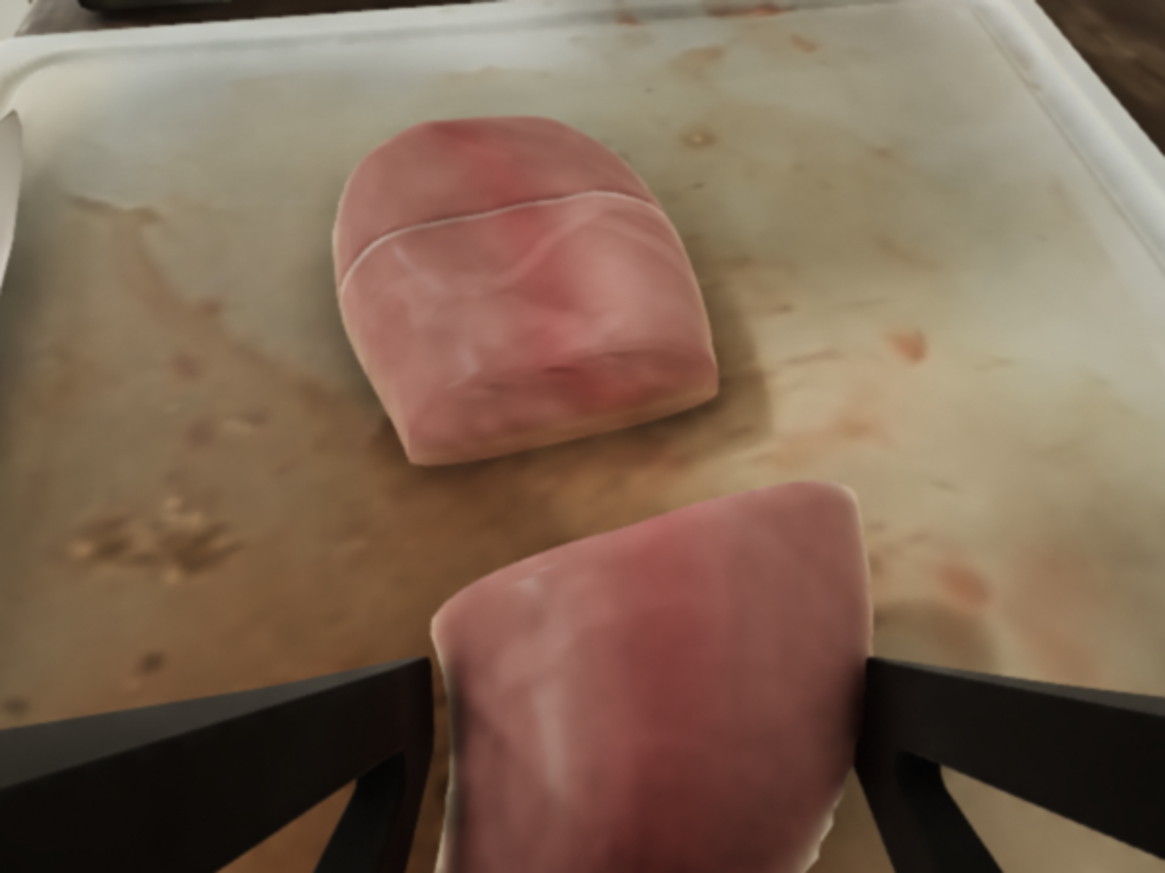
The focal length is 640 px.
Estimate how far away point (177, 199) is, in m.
0.20
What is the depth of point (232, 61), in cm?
23.9
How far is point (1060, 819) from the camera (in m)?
0.11
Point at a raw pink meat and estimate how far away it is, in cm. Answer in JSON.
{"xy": [708, 786], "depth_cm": 7.2}
